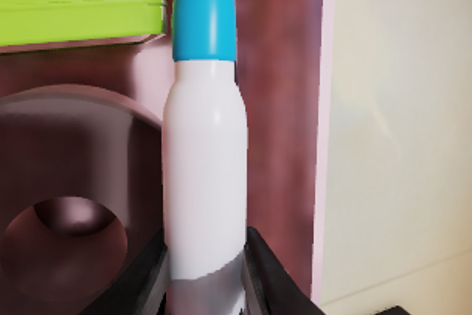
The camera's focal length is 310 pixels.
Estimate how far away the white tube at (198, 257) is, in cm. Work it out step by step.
Actual span ≈ 1.9 cm
Endpoints: (167, 257), (241, 257)
Apparent span = 241 − 167 = 74 px
Depth = focal length × actual span / apparent span = 310 × 1.9 / 74 = 8.0 cm
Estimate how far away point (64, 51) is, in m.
0.13
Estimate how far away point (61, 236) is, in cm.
14.8
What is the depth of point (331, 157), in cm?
19.4
